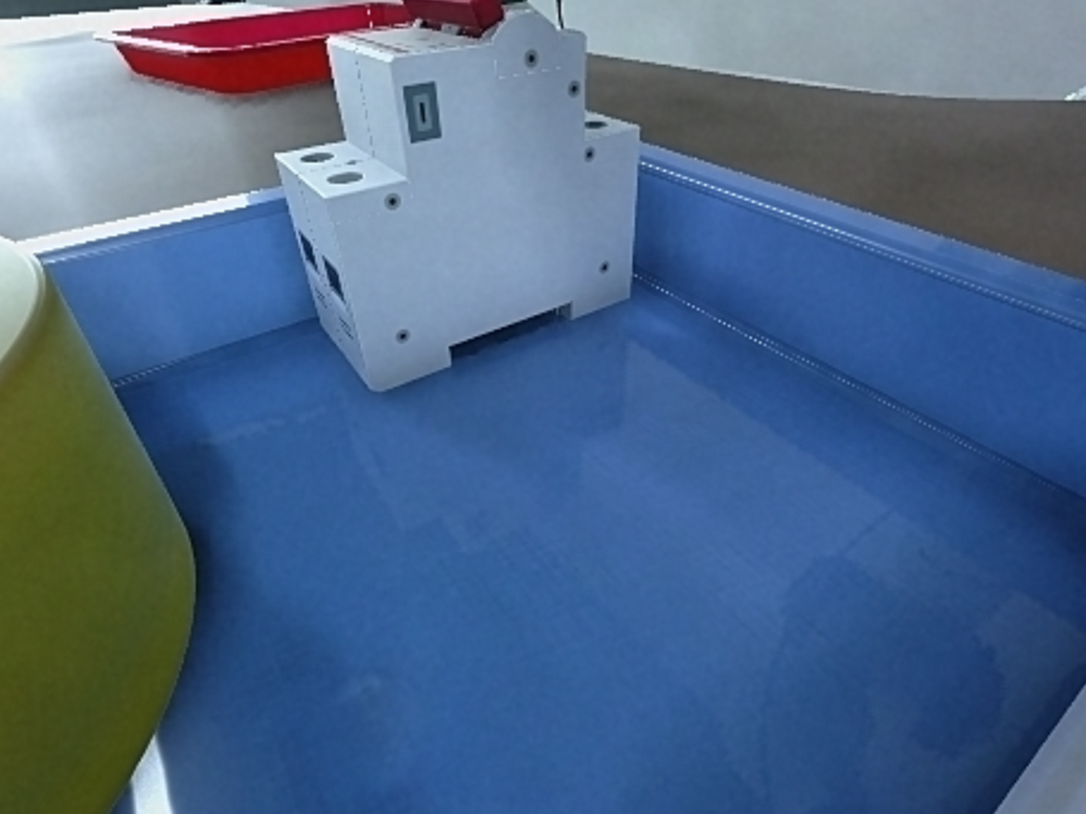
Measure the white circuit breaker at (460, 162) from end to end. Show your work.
True size ≈ 7.9 cm
Edges: (293, 227), (594, 112)
Size in pixels = √((594 - 293)² + (227 - 112)²) = 322 px
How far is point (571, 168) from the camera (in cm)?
14.4
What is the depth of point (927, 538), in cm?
10.6
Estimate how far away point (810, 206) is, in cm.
14.5
